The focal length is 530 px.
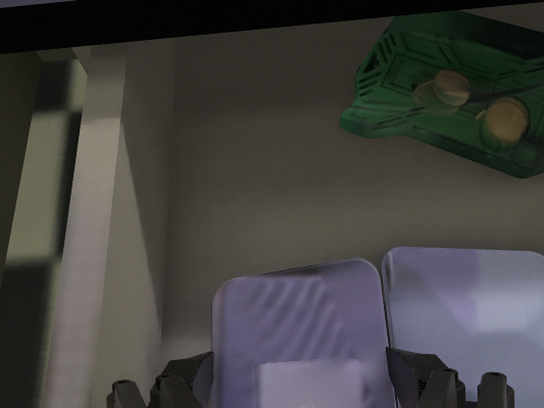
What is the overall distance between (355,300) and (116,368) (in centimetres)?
10.4

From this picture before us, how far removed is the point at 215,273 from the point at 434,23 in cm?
20.6

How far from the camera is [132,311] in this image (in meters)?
0.224

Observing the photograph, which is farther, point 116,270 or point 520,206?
point 520,206

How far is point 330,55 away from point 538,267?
0.576 feet

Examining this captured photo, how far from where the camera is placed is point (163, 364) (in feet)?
0.880

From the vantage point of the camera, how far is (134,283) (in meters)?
0.229

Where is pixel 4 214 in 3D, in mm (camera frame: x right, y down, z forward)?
(-560, 22, 1079)

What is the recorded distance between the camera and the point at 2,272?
106.2 centimetres

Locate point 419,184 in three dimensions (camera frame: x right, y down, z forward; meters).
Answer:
(0.084, -0.011, 0.303)

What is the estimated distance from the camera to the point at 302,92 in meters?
0.332

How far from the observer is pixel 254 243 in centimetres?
29.3

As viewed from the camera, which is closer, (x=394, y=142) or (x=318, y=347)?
(x=318, y=347)

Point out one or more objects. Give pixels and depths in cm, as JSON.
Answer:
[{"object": "green tray", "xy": [451, 94], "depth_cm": 29.8}]

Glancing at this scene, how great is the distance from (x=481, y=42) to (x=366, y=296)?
189 mm

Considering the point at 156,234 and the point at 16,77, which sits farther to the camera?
the point at 16,77

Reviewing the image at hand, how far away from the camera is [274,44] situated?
348 millimetres

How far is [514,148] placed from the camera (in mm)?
295
